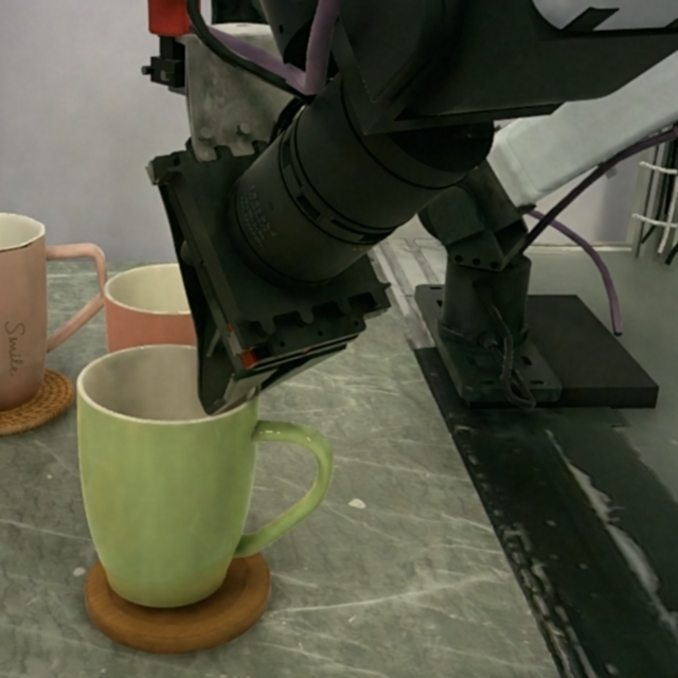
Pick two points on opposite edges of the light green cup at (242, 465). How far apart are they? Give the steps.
Physical size ≈ 11.3 cm
Edge pixels: (81, 486), (333, 454)
Apparent size = sqrt((333 - 81)^2 + (486 - 454)^2) = 254 px
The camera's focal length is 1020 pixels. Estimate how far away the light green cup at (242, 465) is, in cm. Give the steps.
Depth = focal length * physical size / apparent size = 1020 * 11.3 / 254 = 45.4 cm
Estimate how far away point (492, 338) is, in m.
0.727
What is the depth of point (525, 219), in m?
1.074
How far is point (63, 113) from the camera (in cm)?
96.0
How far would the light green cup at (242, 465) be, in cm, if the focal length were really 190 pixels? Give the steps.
Depth = focal length * physical size / apparent size = 190 * 11.3 / 254 = 8.5 cm
